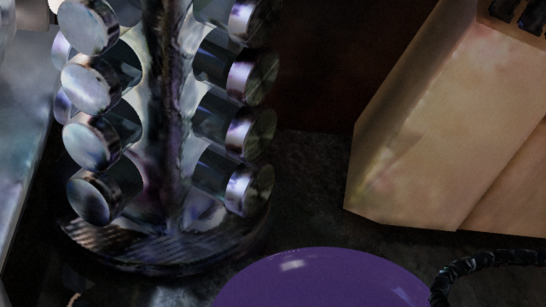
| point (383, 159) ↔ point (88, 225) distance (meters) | 0.24 |
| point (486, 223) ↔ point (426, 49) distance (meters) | 0.15 |
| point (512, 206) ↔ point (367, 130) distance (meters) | 0.14 |
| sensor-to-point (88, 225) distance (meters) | 1.61 |
